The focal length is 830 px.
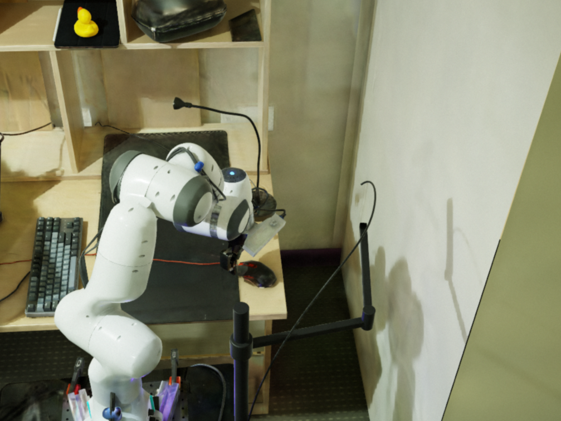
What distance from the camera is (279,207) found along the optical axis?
319.8 cm

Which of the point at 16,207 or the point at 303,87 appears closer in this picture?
the point at 16,207

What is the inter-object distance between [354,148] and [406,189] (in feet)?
2.536

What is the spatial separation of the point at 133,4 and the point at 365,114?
0.882 m

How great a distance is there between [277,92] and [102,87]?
1.908 feet

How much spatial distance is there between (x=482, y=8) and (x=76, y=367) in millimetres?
1292

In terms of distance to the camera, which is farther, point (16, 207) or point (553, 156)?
point (16, 207)

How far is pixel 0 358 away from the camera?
119.98 inches

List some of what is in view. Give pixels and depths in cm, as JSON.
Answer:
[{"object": "black gooseneck stand", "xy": [177, 105], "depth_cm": 216.2}, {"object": "yellow rubber duck", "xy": [87, 31], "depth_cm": 228.2}]

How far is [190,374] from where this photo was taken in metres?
2.144

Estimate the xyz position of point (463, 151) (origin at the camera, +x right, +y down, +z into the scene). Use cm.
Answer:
(38.8, -12.6, 176.3)

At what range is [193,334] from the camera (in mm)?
2569

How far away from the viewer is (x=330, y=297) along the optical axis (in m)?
3.311

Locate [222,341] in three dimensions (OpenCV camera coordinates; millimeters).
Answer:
(-183, 410, 2605)

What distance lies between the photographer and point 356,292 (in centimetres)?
309.0

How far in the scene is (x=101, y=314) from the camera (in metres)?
1.697

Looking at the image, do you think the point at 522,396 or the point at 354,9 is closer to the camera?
the point at 522,396

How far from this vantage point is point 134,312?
7.361ft
